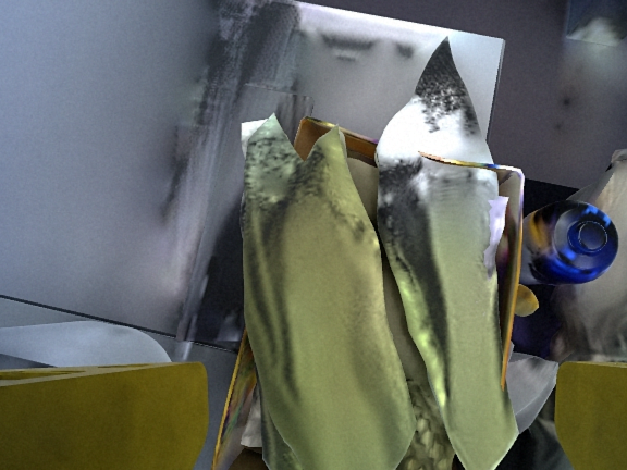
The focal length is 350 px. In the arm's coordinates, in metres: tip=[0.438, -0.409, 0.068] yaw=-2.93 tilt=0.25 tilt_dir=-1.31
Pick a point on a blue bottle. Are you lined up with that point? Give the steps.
Blue bottle: pixel (582, 257)
Spot straight below the gripper: (374, 338)
Gap right in the image ≈ 0.166 m
Gap up in the image ≈ 0.047 m
Image right, in the arm's axes = (cos(yaw), sin(yaw)) = (cos(-2.93), sin(-2.93)) = (-0.978, -0.210)
Image up, in the arm's axes = (-sin(yaw), cos(yaw)) = (0.210, -0.978)
Move = gap right × image right + gap up × image up = 0.166 × (-0.978, -0.210) + 0.047 × (0.210, -0.978) = (-0.152, -0.081) m
New position = tip + move = (0.438, -0.409) + (-0.152, -0.081) = (0.286, -0.490) m
Distance to move = √((-0.152)² + (-0.081)²) = 0.172 m
Lined up (within 0.02 m)? 0.172 ≥ 0.02, so no
